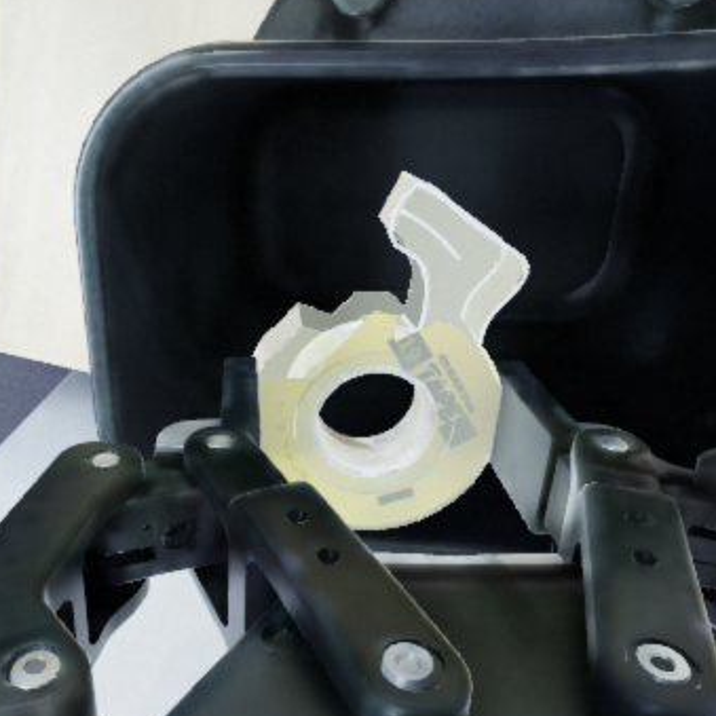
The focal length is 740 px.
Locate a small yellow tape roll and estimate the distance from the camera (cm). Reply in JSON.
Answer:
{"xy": [410, 343], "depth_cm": 15.7}

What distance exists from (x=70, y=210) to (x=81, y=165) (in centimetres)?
18.5

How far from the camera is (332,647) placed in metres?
0.078

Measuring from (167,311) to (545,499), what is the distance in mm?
131

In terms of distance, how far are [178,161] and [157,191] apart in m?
0.021

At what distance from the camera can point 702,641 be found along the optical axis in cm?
8.3

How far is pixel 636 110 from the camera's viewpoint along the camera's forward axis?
308 mm

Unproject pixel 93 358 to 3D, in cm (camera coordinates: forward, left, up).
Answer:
(18.0, 6.7, 0.0)

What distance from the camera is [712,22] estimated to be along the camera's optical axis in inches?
6.27

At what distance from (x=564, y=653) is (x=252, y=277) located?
26.1 cm

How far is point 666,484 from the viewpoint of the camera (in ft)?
0.436

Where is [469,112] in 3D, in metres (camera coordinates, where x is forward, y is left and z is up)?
(0.311, -0.043, 0.098)

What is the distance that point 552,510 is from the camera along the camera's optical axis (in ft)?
0.468

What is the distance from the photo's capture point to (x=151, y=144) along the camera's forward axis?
0.192 m

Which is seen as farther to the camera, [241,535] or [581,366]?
[581,366]

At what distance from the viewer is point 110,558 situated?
11.7cm
